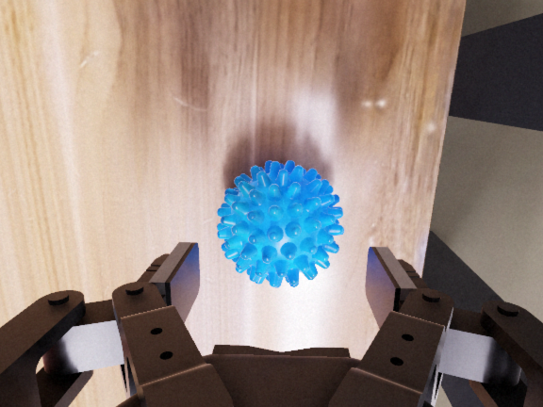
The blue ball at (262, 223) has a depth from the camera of 179 mm.
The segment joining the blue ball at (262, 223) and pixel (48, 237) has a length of 154 mm.
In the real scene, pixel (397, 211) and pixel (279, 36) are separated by 123 mm, point to point.
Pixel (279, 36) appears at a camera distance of 208 mm.
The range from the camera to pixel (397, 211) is 234 mm.
